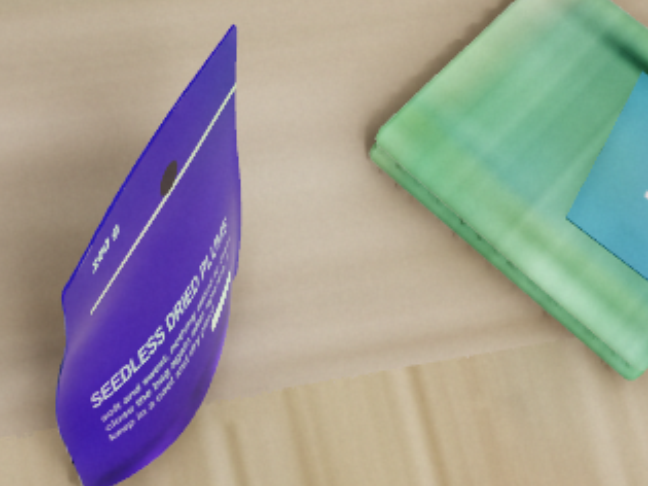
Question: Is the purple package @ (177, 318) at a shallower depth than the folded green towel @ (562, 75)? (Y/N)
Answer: Y.

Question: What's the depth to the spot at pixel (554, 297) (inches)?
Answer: 33.9 inches.

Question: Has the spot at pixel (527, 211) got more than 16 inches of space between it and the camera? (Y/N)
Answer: Y.

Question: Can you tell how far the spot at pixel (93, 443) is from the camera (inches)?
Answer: 30.6 inches.

